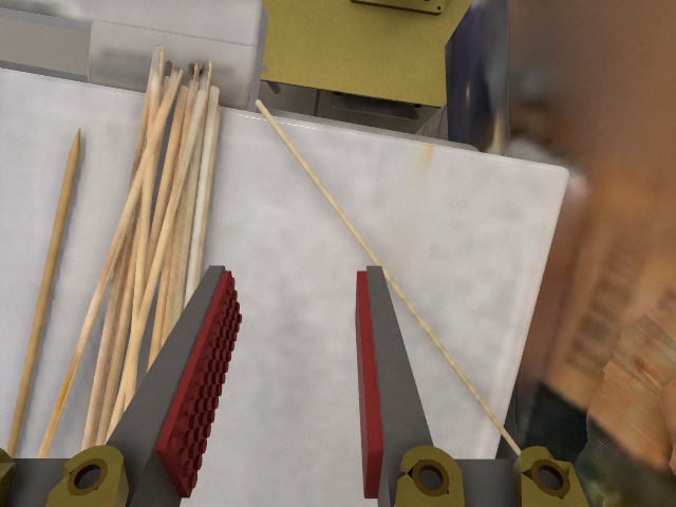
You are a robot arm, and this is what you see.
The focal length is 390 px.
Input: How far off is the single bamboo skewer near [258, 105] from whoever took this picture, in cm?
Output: 17.5
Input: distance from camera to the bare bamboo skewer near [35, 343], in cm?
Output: 19.4
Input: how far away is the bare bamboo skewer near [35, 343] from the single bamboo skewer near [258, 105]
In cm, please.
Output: 16.0
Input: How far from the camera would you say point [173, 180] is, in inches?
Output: 7.1
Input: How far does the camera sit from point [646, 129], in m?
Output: 0.207
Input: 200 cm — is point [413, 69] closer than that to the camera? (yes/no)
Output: yes
